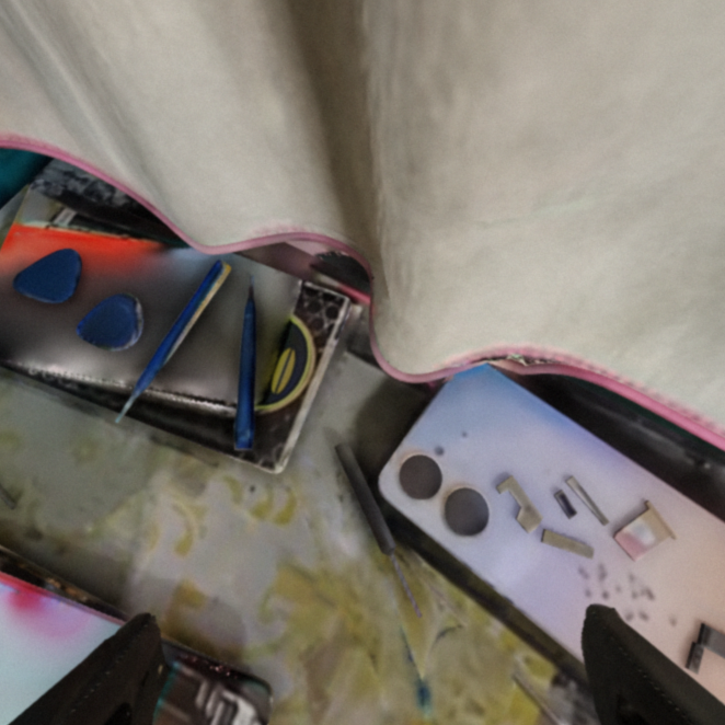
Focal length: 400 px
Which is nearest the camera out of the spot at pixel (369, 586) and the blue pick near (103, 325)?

spot at pixel (369, 586)

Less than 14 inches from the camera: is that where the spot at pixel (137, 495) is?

Yes

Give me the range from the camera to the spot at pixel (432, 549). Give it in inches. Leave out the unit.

6.6

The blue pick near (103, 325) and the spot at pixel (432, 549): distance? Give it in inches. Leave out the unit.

7.3

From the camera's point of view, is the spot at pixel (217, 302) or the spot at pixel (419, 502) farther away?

spot at pixel (217, 302)

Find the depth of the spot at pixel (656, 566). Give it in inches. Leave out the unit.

5.9

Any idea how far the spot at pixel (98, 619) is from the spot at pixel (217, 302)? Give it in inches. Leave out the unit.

5.4

